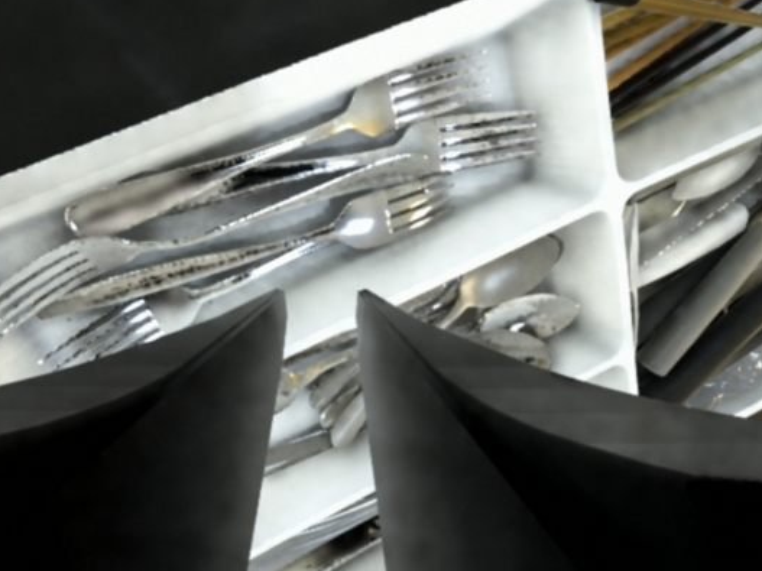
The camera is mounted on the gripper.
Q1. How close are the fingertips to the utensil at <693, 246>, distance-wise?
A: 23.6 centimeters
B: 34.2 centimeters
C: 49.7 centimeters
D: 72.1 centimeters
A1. A: 23.6 centimeters

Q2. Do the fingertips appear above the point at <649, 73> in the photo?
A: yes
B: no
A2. B: no

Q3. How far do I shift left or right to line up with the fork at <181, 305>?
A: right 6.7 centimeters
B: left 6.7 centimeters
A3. B: left 6.7 centimeters

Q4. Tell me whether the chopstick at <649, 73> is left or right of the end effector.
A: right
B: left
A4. A: right

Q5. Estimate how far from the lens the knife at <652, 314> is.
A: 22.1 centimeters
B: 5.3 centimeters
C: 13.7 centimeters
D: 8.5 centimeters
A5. A: 22.1 centimeters

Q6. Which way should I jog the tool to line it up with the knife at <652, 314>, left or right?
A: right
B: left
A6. A: right

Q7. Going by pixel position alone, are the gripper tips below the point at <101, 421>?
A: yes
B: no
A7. B: no

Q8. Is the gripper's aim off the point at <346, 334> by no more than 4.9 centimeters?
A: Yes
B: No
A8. B: No

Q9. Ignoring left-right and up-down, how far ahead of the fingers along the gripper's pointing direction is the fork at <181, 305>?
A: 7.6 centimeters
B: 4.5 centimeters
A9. B: 4.5 centimeters

